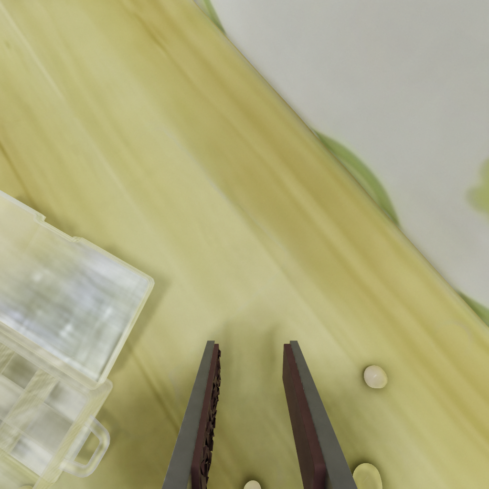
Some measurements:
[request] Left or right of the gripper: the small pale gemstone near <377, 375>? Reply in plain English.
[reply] Pretty sure it's right.
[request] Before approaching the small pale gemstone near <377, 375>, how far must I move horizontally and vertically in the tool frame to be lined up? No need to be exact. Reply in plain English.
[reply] It's 0.08 m to the right and 0.04 m down.
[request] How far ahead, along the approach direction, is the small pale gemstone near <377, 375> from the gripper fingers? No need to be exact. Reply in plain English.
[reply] 0.03 m more.
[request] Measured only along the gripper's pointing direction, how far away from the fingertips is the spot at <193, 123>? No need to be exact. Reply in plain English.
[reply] Approximately 0.13 m.
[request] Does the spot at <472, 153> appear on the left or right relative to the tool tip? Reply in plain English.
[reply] Easy: right.
